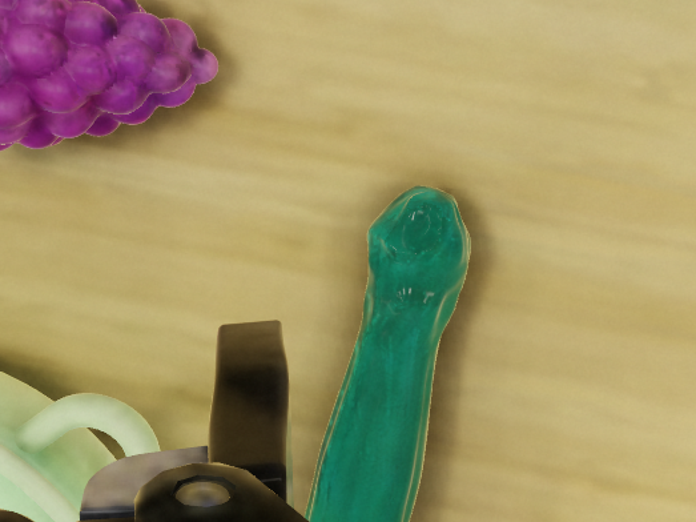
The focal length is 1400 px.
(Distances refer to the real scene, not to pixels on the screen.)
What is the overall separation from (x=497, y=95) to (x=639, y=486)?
108 millimetres

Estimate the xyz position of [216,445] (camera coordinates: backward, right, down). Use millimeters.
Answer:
(-133, -12, 17)

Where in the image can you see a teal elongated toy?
(379, 502)

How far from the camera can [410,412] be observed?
0.34 m

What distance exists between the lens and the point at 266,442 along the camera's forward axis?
132 mm

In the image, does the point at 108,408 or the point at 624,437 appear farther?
the point at 624,437

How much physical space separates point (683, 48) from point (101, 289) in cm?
15.7

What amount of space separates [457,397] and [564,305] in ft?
0.12

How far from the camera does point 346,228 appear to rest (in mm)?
348

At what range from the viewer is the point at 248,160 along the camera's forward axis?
1.137 feet

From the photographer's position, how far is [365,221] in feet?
1.14

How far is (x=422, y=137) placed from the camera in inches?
13.33

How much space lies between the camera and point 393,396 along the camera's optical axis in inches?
13.20

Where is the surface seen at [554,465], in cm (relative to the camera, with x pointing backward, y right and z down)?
(-36.0, 5.3, 5.2)

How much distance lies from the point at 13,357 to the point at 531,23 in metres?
0.16

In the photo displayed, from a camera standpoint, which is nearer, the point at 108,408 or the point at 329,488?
the point at 108,408

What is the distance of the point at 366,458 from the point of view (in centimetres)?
33.8
